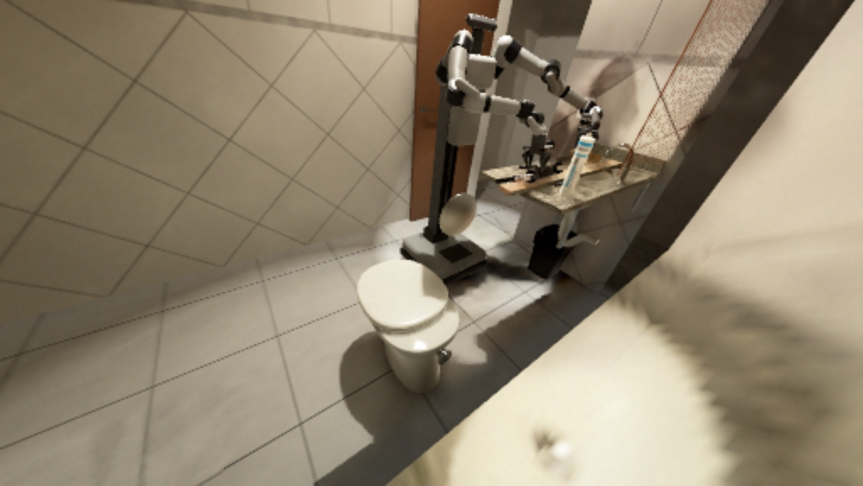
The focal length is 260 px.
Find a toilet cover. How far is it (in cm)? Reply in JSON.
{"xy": [408, 304], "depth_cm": 113.0}
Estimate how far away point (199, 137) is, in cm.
141.8
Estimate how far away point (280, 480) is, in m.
0.945
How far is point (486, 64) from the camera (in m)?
1.237
